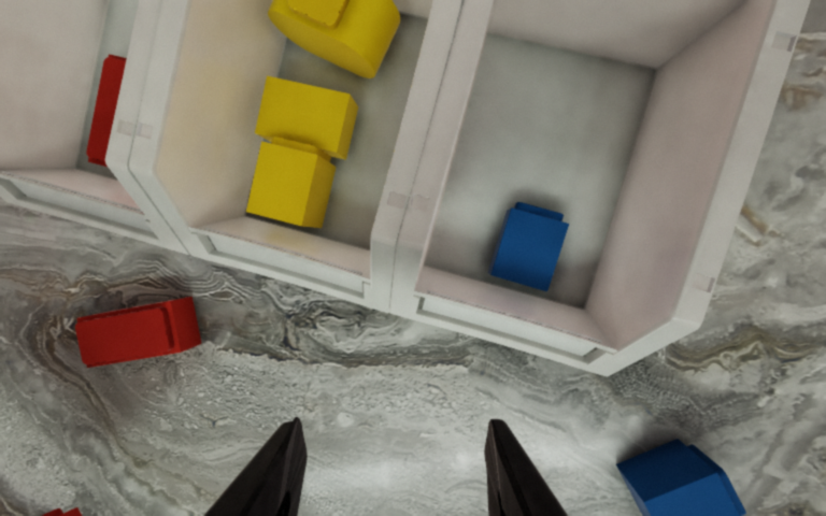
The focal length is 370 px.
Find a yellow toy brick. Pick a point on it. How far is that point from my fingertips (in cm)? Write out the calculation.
Where the fingertips would meet: pixel (394, 435), depth ≈ 9.8 cm
Yellow toy brick: pixel (304, 103), depth ≈ 20.0 cm
Ahead = object depth - fingertip depth = 20.0 - 9.8 = 10.2 cm
Right of the fingertips ≈ -5.4 cm
Down from the fingertips ≈ -13.2 cm
Total distance = √(ahead² + right² + down²) = √(10.2² + (-5.4)² + (-13.2)²) = 17.5 cm
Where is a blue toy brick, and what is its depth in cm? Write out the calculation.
Position in the image: (529, 228)
Edges: (518, 282), (540, 207)
Apparent size = √((540 - 518)² + (282 - 207)²) = 78 px
Physical size ≈ 4.3 cm
Distance = focal length × physical size / apparent size = 370 × 4.3 / 78 = 20.4 cm
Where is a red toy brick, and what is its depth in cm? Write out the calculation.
Position in the image: (173, 326)
Edges: (133, 307), (142, 358)
Apparent size = √((142 - 133)² + (358 - 307)²) = 52 px
Physical size ≈ 3.2 cm
Distance = focal length × physical size / apparent size = 370 × 3.2 / 52 = 22.8 cm
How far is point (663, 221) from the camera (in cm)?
16.1
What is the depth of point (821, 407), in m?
0.207
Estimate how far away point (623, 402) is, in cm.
21.8
